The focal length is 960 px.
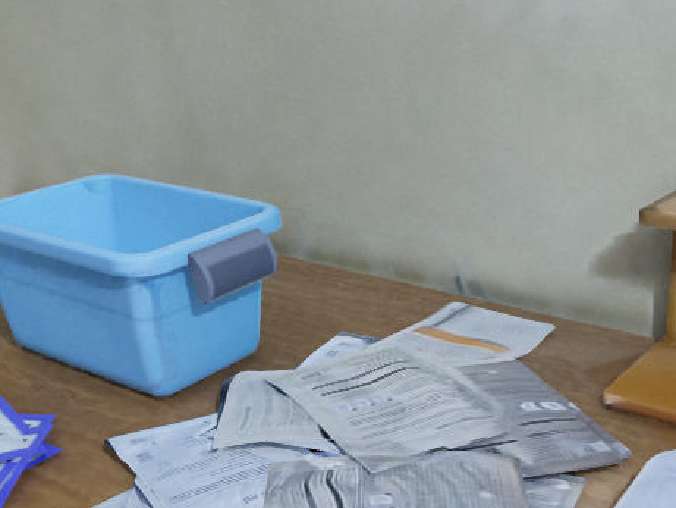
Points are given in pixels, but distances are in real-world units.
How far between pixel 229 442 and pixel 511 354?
269 millimetres

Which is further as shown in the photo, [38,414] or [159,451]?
[38,414]

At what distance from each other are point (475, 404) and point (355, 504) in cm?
15.3

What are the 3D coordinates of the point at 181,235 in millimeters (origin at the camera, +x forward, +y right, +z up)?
(885, -143, 16)

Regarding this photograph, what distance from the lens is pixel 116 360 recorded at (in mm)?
774

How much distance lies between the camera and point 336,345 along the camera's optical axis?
0.845m

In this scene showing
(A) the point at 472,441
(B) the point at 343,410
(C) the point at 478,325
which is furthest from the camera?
(C) the point at 478,325

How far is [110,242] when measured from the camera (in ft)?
3.099

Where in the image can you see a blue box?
(84, 276)

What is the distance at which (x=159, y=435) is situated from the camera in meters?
0.697

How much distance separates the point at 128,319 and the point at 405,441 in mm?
239

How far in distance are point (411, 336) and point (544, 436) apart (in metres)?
0.208

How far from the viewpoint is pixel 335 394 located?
0.716m

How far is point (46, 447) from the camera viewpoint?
69.9 cm

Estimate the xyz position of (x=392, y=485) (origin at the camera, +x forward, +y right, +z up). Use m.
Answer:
(0.598, 0.034, -0.146)

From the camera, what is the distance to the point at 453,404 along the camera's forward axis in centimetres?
69.1

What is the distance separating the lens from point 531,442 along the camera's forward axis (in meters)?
0.654

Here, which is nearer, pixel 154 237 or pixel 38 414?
pixel 38 414
